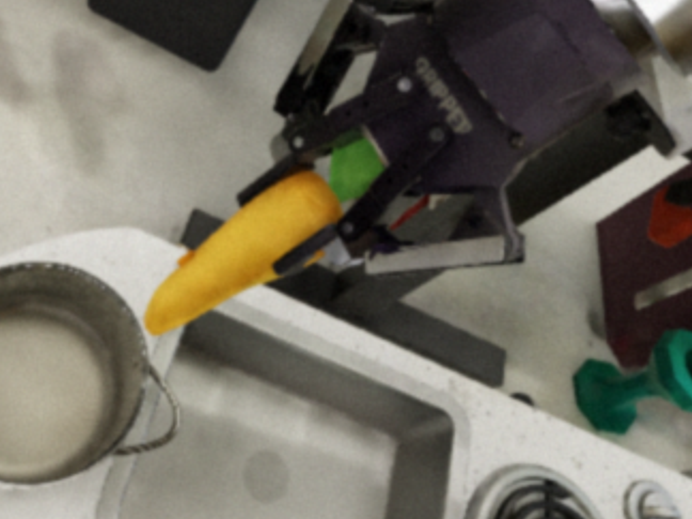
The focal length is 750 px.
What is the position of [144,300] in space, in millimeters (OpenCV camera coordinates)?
(-147, 28, 530)

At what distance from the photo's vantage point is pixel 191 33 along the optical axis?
4.065 ft

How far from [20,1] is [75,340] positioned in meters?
0.944

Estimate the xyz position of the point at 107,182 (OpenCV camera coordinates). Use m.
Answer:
(-0.386, -0.123, 1.161)

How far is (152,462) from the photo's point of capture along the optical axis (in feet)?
1.838

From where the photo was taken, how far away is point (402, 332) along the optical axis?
1.281 m

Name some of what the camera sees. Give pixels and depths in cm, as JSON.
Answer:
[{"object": "silver container", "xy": [69, 379], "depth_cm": 48.6}, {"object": "carrot plush toy", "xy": [297, 214], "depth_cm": 34.6}, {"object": "green flared spool", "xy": [682, 368], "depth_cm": 128.9}]

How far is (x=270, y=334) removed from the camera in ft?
1.859

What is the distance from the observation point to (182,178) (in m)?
1.228

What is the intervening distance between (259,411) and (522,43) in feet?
1.372

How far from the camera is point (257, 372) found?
61.7 centimetres

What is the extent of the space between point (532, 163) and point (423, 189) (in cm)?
55.2

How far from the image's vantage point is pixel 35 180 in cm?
110.4

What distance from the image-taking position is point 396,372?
0.606m
